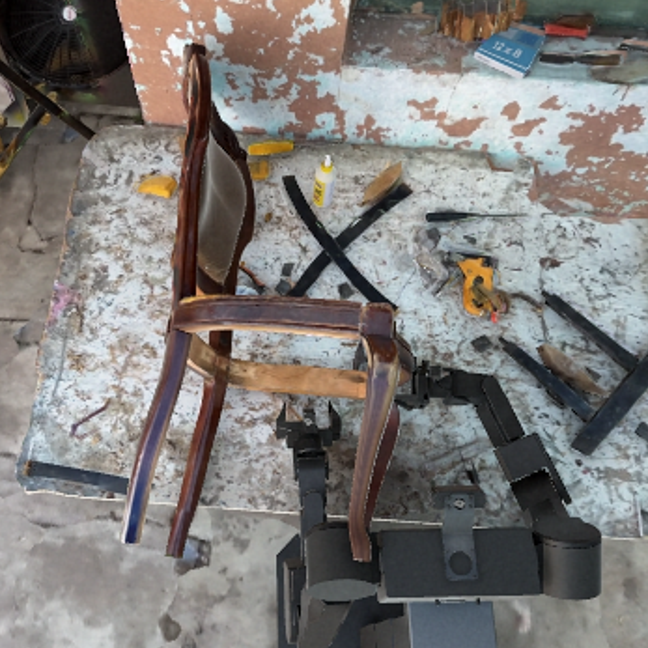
[INFO] measured depth of the point at (249,450): 6.4 feet
[INFO] measured depth of the black strap at pixel (307,217): 7.2 feet
[INFO] z offset the point at (137,137) from the black slat at pixel (51,473): 1.2 feet
[INFO] est. distance the point at (217,198) to the point at (585,288): 3.2 feet
[INFO] est. distance the black strap at pixel (307,217) to the black slat at pixel (51,473): 3.0 feet
[INFO] farther of the point at (38,210) and the point at (226,400): the point at (38,210)
